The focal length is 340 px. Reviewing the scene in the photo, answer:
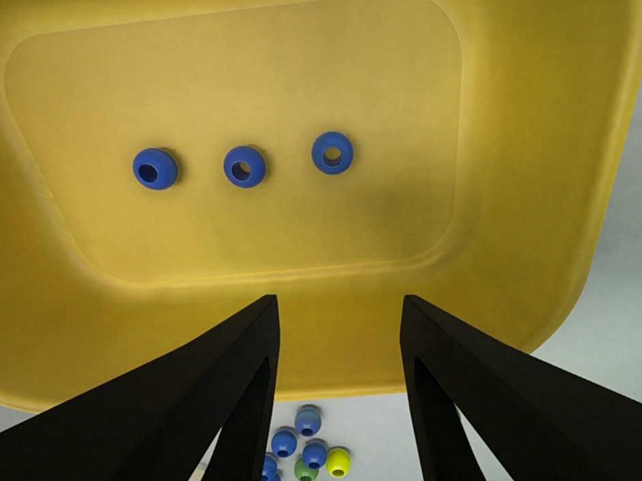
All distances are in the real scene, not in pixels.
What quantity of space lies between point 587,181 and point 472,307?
0.069 m

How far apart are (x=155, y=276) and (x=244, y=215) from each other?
0.065 m

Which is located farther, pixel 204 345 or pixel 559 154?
pixel 559 154

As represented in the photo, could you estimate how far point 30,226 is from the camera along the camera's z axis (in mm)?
170

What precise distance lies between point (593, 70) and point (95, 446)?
0.126m

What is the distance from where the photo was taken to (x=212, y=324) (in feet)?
0.557

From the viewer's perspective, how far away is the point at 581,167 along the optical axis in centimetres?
9.7

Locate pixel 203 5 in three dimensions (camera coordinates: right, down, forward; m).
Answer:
(-0.046, -0.092, 0.136)

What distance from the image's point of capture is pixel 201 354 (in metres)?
0.045

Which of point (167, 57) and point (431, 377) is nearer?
point (431, 377)

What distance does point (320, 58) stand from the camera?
0.467ft

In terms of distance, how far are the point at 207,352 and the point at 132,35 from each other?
15.1 centimetres

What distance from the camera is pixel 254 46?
141 millimetres

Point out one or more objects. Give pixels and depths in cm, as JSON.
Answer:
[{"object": "blue bead", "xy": [235, 168], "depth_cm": 15.3}, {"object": "yellow bead", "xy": [335, 465], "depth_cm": 24.3}]

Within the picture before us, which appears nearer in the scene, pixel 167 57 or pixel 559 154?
pixel 559 154

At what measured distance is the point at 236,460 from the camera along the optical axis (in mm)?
60

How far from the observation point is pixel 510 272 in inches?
5.36

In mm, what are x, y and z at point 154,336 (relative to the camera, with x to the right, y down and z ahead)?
(-81, 47, 168)
